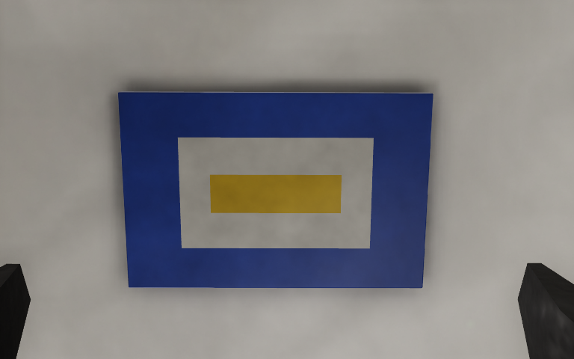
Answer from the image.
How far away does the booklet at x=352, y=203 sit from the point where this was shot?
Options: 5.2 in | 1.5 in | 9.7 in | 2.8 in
5.2 in
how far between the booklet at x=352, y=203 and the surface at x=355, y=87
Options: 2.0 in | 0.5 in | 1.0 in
1.0 in
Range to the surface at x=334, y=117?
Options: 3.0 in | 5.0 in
5.0 in
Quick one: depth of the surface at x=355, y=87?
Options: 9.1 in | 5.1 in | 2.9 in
5.1 in
